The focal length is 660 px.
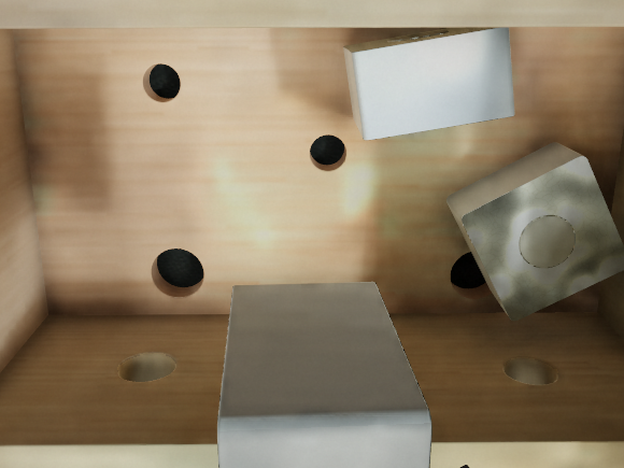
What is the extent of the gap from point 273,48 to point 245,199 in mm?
46

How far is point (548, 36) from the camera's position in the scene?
19.2 centimetres

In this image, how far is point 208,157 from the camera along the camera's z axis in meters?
0.20

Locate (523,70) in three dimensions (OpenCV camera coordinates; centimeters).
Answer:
(6.2, -4.8, 19.5)

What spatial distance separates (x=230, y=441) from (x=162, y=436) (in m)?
0.10

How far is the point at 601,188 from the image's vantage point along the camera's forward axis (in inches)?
8.10

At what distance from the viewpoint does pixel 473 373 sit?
0.18m

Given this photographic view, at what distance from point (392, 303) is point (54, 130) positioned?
118 millimetres

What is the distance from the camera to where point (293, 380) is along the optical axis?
72 millimetres

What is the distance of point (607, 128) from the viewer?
20.0cm

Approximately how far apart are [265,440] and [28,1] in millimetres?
97

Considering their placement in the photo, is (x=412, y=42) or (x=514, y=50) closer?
(x=412, y=42)

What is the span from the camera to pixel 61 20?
123 mm

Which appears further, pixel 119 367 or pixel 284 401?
pixel 119 367

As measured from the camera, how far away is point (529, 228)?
0.19 meters

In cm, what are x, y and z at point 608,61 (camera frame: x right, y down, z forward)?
(8.6, -5.0, 19.4)

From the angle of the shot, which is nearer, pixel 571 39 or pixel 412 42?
pixel 412 42
